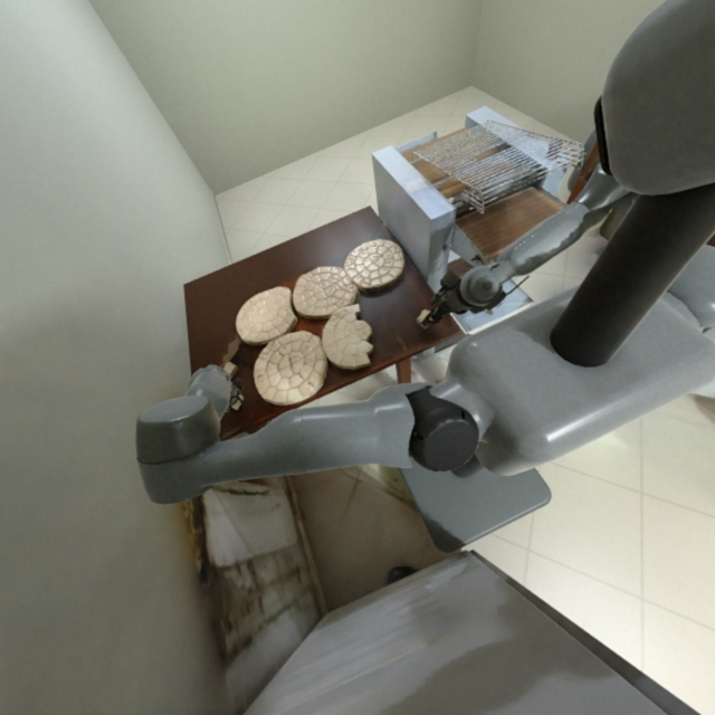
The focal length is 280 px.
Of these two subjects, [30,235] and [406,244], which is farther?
[406,244]

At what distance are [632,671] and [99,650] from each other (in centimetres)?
80.9

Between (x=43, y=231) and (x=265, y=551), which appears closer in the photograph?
(x=43, y=231)

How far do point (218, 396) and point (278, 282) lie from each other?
86.0 cm

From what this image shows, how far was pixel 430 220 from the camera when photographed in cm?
92.4

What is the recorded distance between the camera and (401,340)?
1.017 metres

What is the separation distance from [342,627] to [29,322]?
4.159 ft

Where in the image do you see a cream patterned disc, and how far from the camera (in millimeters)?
[291,355], 1041 millimeters

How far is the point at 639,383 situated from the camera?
1.112 ft

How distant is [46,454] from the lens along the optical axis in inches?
21.71

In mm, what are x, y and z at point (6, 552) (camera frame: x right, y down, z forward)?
(-548, 304, 441)

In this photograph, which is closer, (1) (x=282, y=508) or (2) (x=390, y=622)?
(2) (x=390, y=622)

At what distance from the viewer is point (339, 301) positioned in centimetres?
112.2

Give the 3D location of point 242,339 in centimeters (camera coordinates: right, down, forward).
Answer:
(-45.4, -7.3, 112.2)

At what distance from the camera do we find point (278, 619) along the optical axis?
1.009 meters

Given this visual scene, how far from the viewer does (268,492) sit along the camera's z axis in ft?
4.473

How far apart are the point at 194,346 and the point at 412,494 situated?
1167mm

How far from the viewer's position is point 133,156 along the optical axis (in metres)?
1.591
